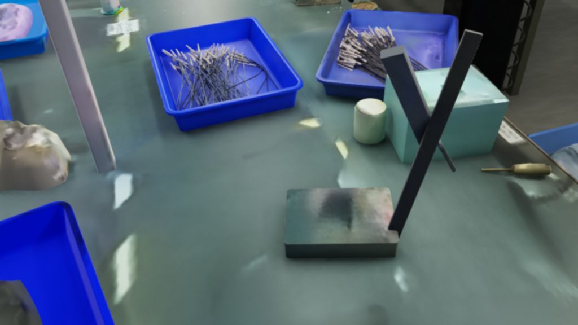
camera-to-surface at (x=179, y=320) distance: 24.5 in.
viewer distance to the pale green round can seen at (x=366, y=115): 33.4 in.
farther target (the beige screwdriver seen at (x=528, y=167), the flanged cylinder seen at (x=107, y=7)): The flanged cylinder.
